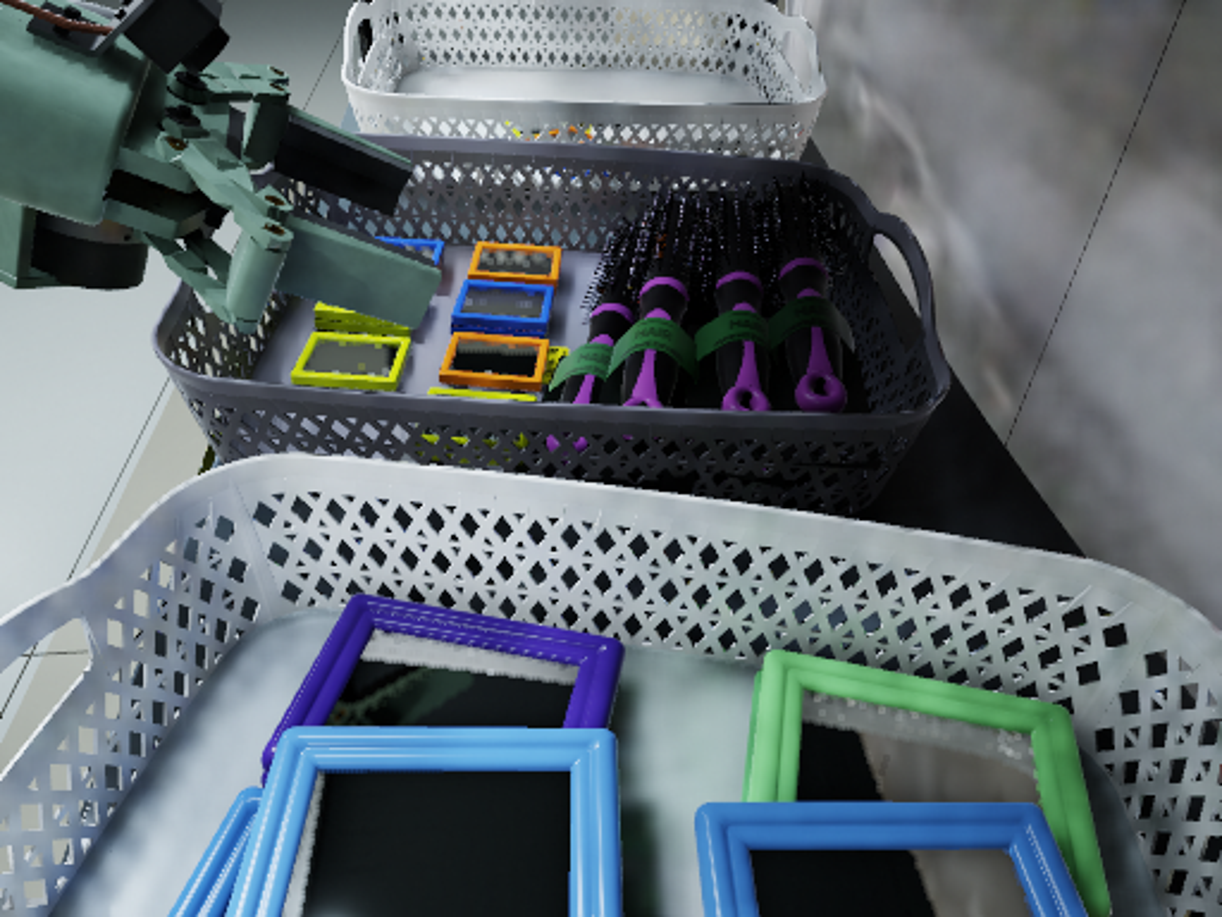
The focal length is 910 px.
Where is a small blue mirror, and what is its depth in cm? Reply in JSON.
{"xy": [507, 311], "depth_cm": 50.3}
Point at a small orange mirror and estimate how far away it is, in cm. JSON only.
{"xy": [526, 373], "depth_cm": 47.0}
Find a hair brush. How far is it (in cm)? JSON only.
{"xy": [738, 388], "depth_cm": 39.6}
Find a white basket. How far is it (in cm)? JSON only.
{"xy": [256, 679], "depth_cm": 32.2}
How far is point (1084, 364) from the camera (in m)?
0.42
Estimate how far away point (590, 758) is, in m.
0.27
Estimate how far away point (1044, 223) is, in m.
0.46
